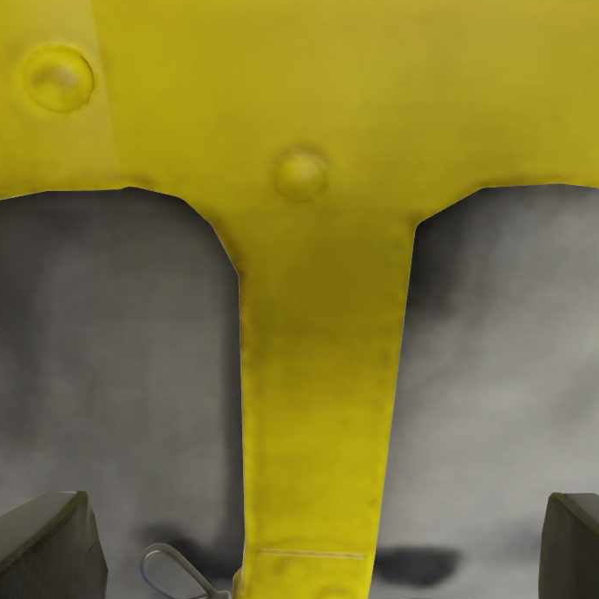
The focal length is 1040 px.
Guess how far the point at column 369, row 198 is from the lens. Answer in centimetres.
Roughly 11 centimetres.
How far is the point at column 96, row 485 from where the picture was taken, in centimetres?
Around 16 centimetres.
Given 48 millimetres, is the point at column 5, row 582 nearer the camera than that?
Nope
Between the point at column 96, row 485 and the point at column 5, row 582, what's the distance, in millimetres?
Best guess: 83 millimetres.
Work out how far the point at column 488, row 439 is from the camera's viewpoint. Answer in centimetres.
It's roughly 15 centimetres from the lens.
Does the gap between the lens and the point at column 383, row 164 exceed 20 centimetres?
Nope
